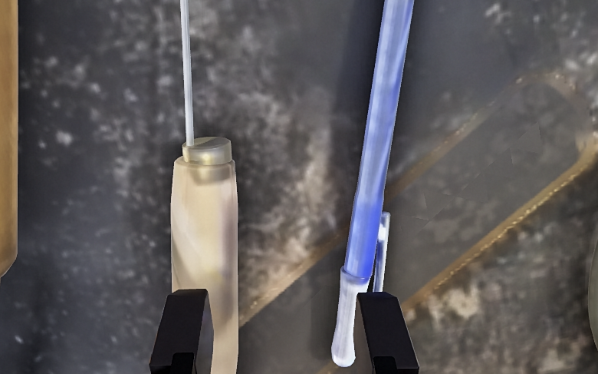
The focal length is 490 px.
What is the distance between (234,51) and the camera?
13.8cm

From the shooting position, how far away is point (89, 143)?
5.69 inches

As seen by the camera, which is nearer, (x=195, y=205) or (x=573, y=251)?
(x=195, y=205)

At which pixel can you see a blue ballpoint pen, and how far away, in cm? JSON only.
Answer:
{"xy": [372, 168], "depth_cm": 14.1}

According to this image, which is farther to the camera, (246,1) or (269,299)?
(269,299)

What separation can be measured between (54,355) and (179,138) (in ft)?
0.299

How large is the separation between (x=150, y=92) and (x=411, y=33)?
77 mm

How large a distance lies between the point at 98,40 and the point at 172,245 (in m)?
0.062

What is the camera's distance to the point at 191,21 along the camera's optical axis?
134 millimetres

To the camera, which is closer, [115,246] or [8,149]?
[8,149]

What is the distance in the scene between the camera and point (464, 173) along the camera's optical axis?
0.156 m

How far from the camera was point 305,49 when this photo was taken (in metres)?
0.139

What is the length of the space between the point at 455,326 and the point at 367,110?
0.262ft

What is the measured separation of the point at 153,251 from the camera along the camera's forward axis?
0.516 ft

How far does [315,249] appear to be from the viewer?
0.160 m

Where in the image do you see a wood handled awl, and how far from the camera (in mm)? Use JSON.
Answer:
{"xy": [193, 266], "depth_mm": 137}

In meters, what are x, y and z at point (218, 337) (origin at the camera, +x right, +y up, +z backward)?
(-0.024, -0.044, -0.144)

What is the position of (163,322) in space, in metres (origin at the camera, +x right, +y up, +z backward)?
(-0.027, -0.026, -0.095)

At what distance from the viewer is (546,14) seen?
5.57 inches
